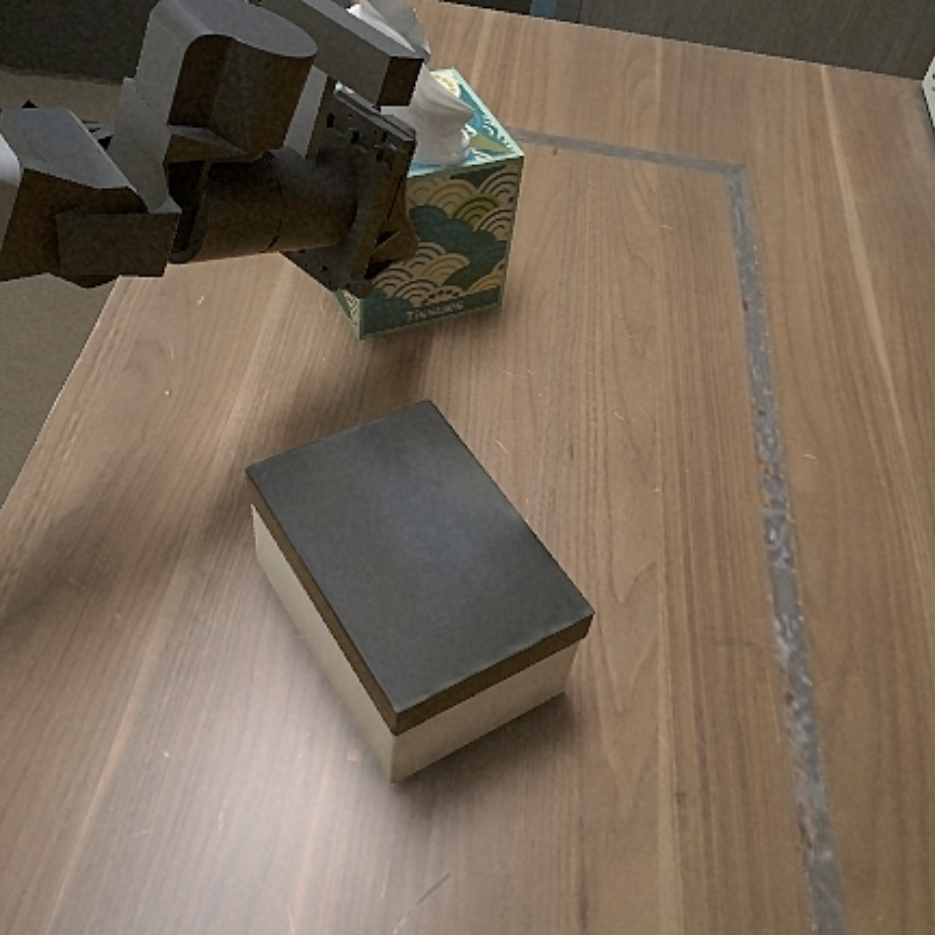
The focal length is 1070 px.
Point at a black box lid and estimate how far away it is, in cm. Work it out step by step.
Location: (416, 505)
Edges: (318, 611), (506, 497)
Apparent size = √((506 - 318)² + (611 - 497)²) = 220 px
True size ≈ 11.6 cm
Depth = focal length · true size / apparent size = 1070 · 11.6 / 220 = 56.4 cm
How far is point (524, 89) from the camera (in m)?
0.995
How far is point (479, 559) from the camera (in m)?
0.544
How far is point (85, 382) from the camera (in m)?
0.698
